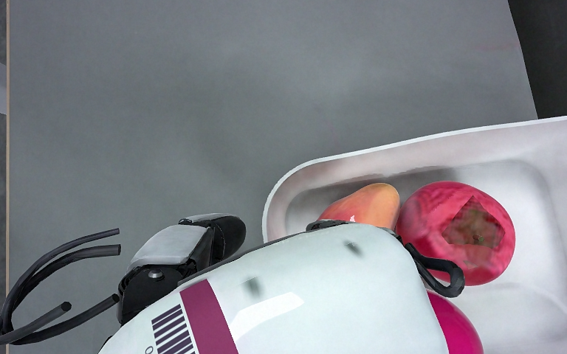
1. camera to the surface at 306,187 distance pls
Around 9.5 in.
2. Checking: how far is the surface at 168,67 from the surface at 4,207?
Around 57.9 in.
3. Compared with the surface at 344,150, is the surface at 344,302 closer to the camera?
Yes.
